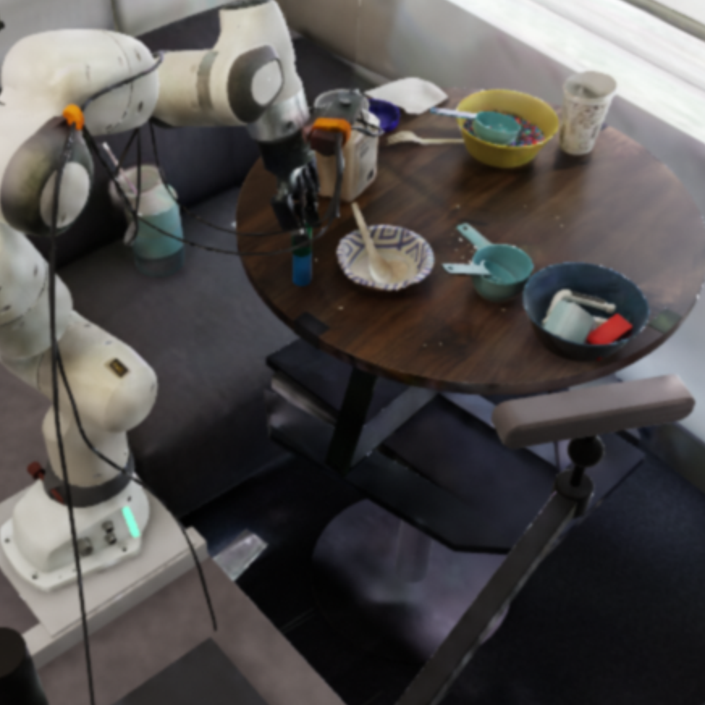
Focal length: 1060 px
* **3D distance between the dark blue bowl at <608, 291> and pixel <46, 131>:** 3.0 ft.
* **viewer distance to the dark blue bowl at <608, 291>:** 5.3 ft.
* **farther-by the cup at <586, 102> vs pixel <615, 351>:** 0.9 ft.
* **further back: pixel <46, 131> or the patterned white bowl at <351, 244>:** The patterned white bowl at <351, 244>.
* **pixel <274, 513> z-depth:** 8.7 ft.
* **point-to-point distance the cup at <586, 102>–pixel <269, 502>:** 4.3 ft.
